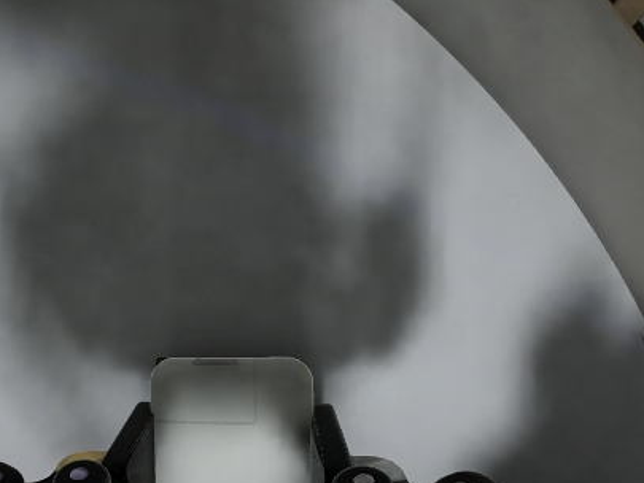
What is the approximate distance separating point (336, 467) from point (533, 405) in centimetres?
10.3

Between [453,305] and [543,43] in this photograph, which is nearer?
[453,305]

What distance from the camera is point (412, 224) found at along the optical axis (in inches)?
5.98

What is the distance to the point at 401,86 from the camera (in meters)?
0.163

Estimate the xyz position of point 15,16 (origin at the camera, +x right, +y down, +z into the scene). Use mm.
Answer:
(-139, -113, 149)

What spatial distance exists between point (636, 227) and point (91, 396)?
0.817 ft

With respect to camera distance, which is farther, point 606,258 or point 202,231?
point 606,258

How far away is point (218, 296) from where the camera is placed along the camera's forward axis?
0.138 m

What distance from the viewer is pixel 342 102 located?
0.518 feet

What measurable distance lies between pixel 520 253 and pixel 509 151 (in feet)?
0.136

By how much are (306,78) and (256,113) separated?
24 mm

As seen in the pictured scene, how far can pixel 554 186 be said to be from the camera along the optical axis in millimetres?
164

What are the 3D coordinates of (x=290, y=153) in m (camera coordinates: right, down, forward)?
(-0.011, -0.031, 0.151)

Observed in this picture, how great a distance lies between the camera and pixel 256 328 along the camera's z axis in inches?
5.43

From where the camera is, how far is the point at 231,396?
4.09 inches

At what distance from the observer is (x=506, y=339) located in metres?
0.149

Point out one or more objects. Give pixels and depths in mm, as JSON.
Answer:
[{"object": "white power adapter", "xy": [205, 431], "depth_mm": 101}]
